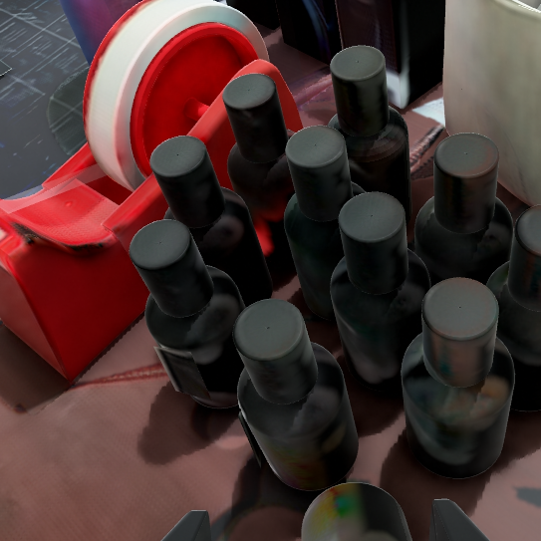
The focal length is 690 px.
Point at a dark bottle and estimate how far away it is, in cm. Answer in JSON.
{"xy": [468, 397], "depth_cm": 20.5}
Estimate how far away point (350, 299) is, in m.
0.233
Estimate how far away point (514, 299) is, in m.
0.219
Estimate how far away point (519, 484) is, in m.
0.244
